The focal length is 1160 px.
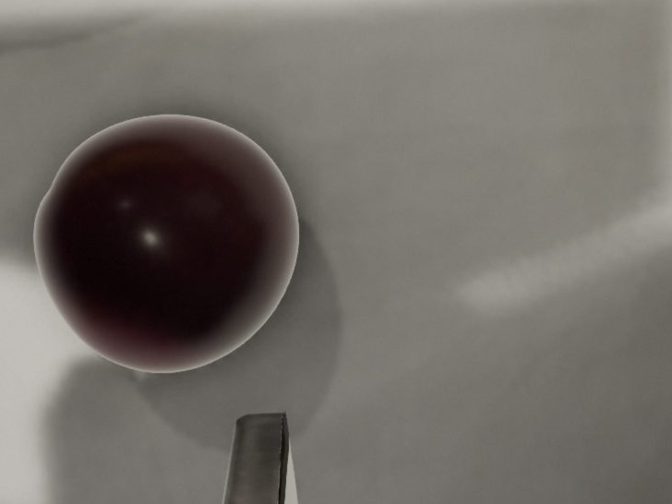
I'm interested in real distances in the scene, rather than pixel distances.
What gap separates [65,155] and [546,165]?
0.105 metres

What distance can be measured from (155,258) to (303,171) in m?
0.057

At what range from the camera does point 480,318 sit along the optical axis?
0.264m

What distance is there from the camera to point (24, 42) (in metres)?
0.247

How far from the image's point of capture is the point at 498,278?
0.858 feet

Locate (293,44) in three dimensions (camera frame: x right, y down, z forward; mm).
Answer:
(-9, -44, 248)

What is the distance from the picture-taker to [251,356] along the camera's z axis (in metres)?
0.265

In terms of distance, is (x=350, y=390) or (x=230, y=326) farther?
(x=350, y=390)

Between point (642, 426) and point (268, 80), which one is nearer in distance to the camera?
point (268, 80)

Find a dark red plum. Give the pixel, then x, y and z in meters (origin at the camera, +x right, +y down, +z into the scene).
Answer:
(121,269), at (-0.038, 0.003, 0.207)

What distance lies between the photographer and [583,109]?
252 mm

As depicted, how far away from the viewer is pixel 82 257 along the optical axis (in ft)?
0.685

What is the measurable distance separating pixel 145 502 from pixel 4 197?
0.260 feet

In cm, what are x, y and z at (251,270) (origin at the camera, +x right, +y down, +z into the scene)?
(-1.6, 0.3, 21.7)

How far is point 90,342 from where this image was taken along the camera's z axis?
0.224m

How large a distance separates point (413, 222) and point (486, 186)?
0.018 meters

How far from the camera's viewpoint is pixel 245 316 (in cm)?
22.3

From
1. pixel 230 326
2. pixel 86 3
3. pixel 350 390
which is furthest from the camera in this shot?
pixel 350 390
